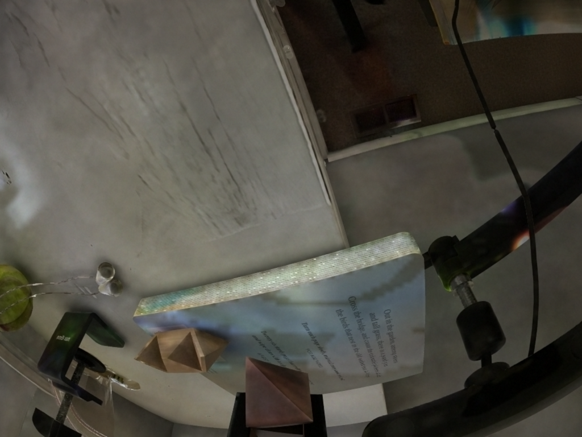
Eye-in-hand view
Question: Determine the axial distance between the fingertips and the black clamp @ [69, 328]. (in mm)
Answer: 71 mm more.

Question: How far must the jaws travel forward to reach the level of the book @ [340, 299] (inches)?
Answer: The book @ [340, 299] is 1.9 in ahead.

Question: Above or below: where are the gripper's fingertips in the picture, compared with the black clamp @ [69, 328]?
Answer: The gripper's fingertips appear below the black clamp @ [69, 328] in the picture.

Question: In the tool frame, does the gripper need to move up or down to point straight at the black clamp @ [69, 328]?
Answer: You'd move down.

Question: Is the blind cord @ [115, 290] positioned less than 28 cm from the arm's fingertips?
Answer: yes

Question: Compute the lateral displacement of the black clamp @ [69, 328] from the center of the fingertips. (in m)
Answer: Something like 0.187 m left.

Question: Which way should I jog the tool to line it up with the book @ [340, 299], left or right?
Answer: Right, as far as I can tell.

